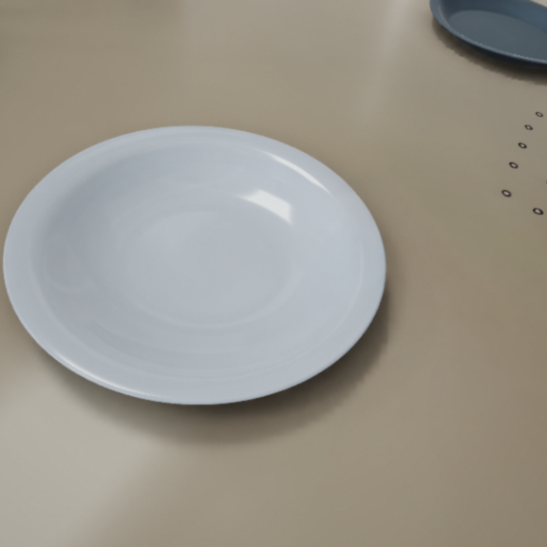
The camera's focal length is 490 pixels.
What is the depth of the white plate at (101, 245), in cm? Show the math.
Actual size ≈ 16.6 cm
Opposite edges: (3, 265), (386, 265)
Apparent size = 386 - 3 = 383 px
Distance from the camera = focal length · actual size / apparent size = 490 · 16.6 / 383 = 21.2 cm
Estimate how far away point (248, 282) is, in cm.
23.7
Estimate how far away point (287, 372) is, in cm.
18.9
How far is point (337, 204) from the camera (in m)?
0.260
